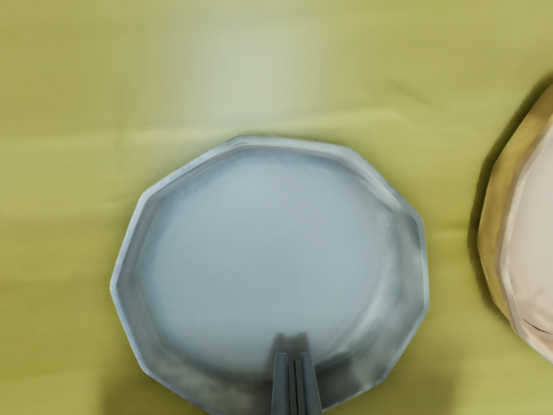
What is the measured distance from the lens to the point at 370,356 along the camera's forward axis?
12.6cm

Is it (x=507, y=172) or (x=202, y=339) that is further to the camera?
(x=202, y=339)

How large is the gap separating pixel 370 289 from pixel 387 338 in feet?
0.067

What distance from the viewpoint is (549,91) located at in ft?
0.336

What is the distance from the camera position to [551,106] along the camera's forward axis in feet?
0.317

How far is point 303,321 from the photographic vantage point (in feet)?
0.405

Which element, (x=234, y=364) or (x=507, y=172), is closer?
(x=507, y=172)

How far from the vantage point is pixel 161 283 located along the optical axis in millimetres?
116

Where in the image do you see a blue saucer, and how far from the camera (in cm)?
[323, 253], 11.6 cm

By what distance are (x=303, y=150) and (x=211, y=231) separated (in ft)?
0.146

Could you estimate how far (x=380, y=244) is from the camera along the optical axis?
0.117m

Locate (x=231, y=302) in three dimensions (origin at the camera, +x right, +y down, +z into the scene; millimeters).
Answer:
(-18, 37, 119)

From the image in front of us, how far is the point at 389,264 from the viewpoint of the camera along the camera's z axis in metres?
0.120

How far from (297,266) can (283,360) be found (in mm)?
34

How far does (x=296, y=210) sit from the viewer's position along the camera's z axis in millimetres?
111

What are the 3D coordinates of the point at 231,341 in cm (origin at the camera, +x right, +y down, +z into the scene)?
(-1.8, 5.5, 12.4)

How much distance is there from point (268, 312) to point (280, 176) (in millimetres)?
54
